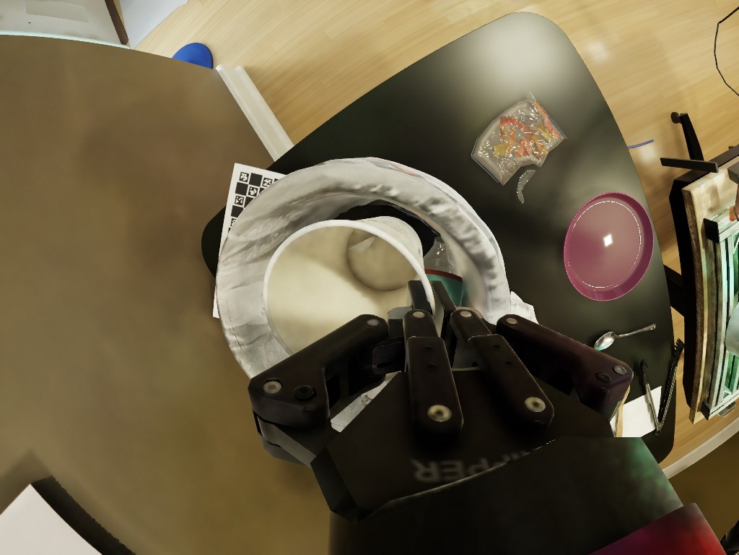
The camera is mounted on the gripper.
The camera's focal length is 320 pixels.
Tell me the distance from the viewpoint to the clear bag near x=497, y=144. Measure in millimetres.
Answer: 415
Checking: how far is the purple plate near x=602, y=246 from my camera right now, in millimetres?
Answer: 441
From the camera's point of view, which is nearer: pixel x=195, y=34 or pixel x=680, y=254?
Answer: pixel x=680, y=254
is pixel x=362, y=140 further away than 200 millimeters from cam
Answer: yes
Answer this for the image: pixel x=58, y=195 closer to the camera than pixel x=415, y=357?
Answer: no
distance camera pixel x=360, y=120
Measure in millimetres.
Answer: 464
Could you tell me how far apart pixel x=688, y=205 and the purple plate near x=602, y=246 really are, in millimetres?
Answer: 192
